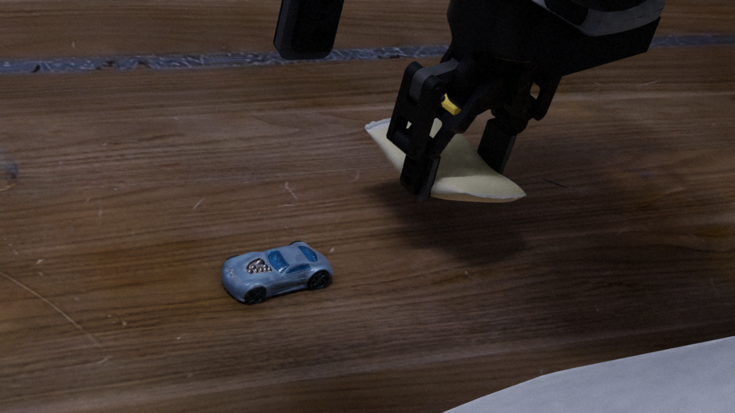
1. Depth estimate for the toy car seen at x=259, y=284, please.
Around 884 mm
2. Which is at less depth: pixel x=426, y=32 or pixel x=604, y=396?
Pixel x=604, y=396
3. Need to know the nearer one: pixel x=365, y=389 or pixel x=619, y=386.
Pixel x=619, y=386
4. distance camera pixel x=667, y=234
Around 1067 mm
